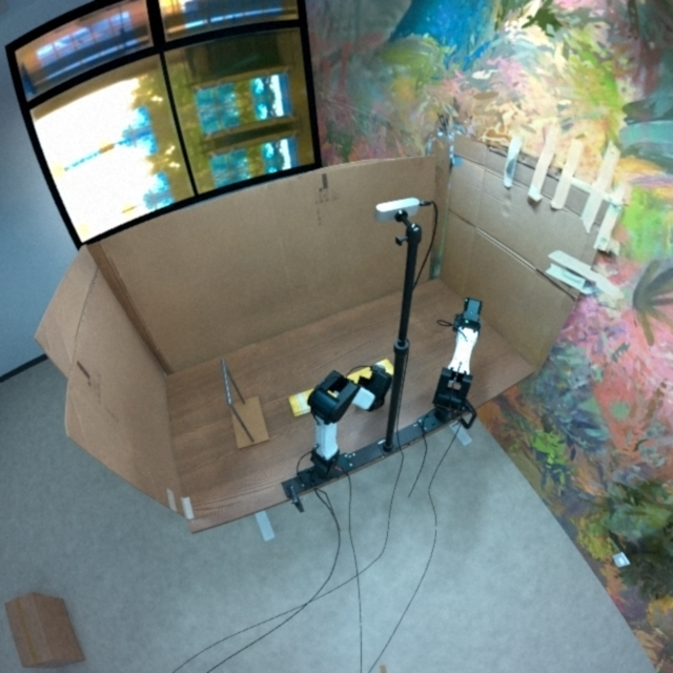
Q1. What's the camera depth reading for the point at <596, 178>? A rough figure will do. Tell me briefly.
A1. Roughly 78 cm.

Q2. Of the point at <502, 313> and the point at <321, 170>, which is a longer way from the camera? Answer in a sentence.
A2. The point at <502, 313> is the more distant one.

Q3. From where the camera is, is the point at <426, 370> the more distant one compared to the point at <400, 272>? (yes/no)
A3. No.

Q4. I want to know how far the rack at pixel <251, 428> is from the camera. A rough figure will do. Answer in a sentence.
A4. I'd estimate 128 cm.

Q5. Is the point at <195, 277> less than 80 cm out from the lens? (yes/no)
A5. No.

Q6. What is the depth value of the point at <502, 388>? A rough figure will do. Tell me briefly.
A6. Estimated at 133 cm.

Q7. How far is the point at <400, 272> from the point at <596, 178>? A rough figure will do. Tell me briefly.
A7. roughly 111 cm

